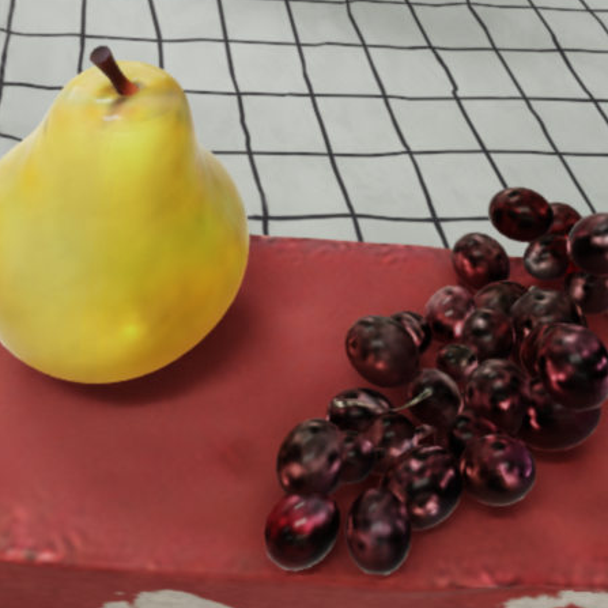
What is the Euclidean distance between the spot at (36, 354) and the yellow pear at (78, 212)?
A) 24.0 cm B) 7.4 cm C) 4.1 cm D) 13.4 cm
C
What is the Euclidean distance between the spot at (65, 155) and the spot at (494, 495)?
A) 12.7 cm B) 7.9 cm C) 4.9 cm D) 20.5 cm
A
What is the Euclidean distance between the spot at (10, 384) and the spot at (544, 509)?
A) 15.0 cm B) 28.0 cm
A
